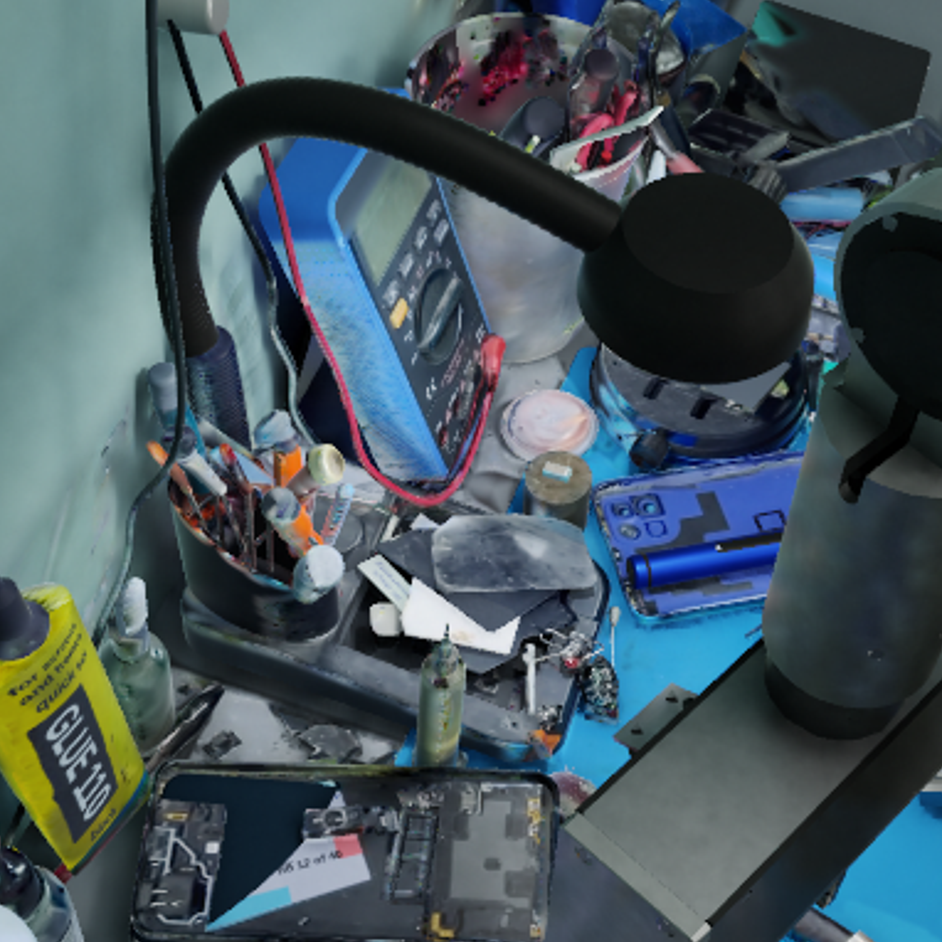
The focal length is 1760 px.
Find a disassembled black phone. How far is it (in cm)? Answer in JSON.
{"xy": [479, 874], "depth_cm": 70.5}
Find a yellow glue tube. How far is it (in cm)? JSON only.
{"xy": [33, 736], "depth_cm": 62.7}
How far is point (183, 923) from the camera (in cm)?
68.5
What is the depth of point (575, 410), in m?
0.870
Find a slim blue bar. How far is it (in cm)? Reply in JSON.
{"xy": [755, 548], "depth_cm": 81.6}
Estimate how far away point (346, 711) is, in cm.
77.4
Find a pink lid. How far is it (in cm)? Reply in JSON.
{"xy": [543, 413], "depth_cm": 86.9}
